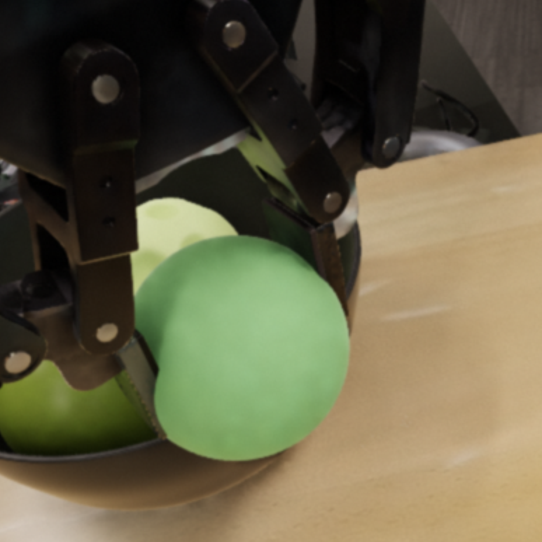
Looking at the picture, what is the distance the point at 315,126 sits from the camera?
0.188 metres

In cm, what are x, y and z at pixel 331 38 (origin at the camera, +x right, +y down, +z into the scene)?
(1.5, -5.6, 20.8)

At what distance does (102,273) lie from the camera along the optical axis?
179 millimetres

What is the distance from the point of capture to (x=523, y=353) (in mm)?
330

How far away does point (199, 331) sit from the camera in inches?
7.85

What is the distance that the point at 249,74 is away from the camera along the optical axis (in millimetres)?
169

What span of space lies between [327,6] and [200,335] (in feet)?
0.275

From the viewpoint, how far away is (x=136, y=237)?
174 millimetres

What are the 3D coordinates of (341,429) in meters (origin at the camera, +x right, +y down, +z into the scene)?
(0.027, 0.062, 0.322)

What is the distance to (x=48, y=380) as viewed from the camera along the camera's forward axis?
285 mm

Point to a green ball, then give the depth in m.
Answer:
(266,336), 0.199 m

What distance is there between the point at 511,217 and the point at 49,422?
0.765 feet

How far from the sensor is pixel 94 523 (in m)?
0.315

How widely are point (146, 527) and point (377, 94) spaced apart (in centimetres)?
18.9

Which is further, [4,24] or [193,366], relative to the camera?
[193,366]

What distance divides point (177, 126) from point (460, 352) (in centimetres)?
20.1
